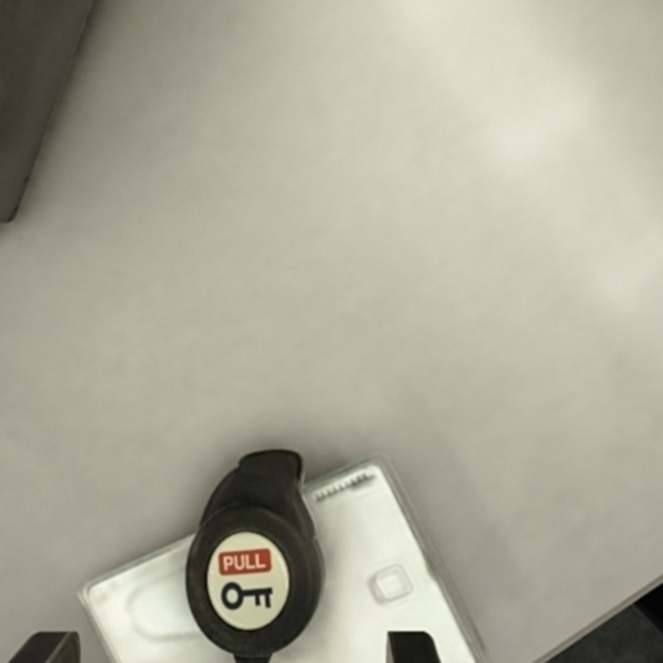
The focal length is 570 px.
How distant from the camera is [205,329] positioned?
14.8 cm

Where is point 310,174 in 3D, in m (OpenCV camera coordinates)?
(-0.005, -0.041, 0.144)

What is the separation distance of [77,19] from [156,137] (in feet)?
0.104

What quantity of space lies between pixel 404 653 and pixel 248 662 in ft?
0.183

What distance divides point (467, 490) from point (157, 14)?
0.481 feet

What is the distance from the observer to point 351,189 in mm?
145

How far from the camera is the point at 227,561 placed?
0.129 m

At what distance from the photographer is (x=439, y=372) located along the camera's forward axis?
14.9cm

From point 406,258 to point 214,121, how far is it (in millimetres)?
61

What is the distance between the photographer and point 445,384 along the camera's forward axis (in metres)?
0.149

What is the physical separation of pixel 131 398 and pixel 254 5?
10.6cm

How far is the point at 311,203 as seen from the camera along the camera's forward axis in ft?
0.476

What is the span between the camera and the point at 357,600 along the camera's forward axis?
0.140m

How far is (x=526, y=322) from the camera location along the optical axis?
0.486 ft

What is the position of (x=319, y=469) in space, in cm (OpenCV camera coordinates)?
(-0.3, 3.6, 15.1)

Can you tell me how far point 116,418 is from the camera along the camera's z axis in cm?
14.9

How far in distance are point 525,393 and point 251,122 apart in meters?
0.100

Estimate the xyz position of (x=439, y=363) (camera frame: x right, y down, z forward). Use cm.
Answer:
(2.8, 0.8, 14.9)
